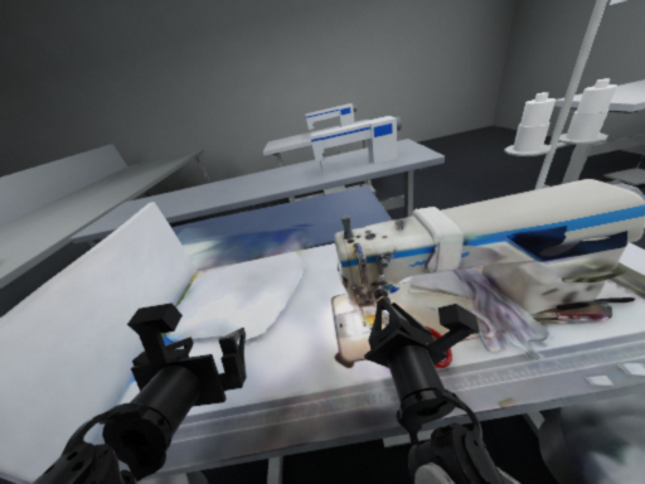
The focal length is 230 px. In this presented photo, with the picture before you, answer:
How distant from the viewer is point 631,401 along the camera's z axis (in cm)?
48.5

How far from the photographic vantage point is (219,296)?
2.202 ft

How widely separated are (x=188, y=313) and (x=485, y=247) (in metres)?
0.709

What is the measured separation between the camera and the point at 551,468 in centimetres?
53.3

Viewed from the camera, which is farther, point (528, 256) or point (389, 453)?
point (389, 453)

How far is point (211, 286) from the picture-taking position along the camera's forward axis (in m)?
0.717

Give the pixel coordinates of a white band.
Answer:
(446, 242)

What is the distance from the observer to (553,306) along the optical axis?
0.465 meters

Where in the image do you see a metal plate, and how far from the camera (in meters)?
[347,333], 0.516 meters

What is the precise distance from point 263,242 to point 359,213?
42.4 centimetres

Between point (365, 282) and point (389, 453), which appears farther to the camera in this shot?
point (389, 453)

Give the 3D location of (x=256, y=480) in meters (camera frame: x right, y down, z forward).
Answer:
(-0.255, 0.919, 0.904)

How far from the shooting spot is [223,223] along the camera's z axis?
3.907ft

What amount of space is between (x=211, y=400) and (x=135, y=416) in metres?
0.090

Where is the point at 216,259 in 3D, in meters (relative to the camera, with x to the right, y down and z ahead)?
(-0.430, 0.069, 0.950)

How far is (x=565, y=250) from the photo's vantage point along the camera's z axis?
37.9 cm

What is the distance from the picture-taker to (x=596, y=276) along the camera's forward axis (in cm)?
40.1

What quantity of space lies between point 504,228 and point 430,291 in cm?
23.3

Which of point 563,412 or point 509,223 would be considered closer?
point 509,223
